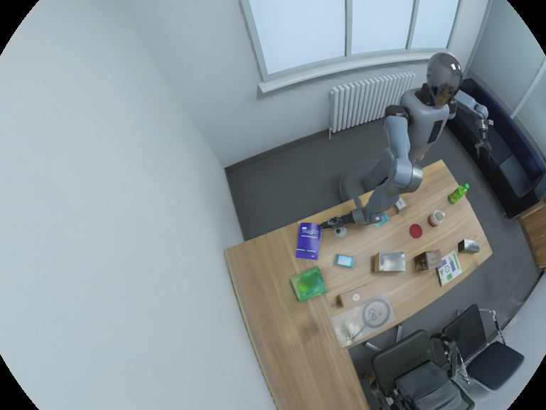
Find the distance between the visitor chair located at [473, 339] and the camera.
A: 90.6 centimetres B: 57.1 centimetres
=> A: 90.6 centimetres
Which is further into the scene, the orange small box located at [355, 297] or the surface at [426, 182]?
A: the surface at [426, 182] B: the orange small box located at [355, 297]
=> A: the surface at [426, 182]
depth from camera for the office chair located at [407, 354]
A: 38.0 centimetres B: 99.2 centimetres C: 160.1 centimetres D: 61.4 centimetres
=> B: 99.2 centimetres
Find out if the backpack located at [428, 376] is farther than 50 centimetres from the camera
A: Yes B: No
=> A: Yes
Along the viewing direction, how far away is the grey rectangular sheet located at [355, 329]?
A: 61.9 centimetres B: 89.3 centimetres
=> B: 89.3 centimetres
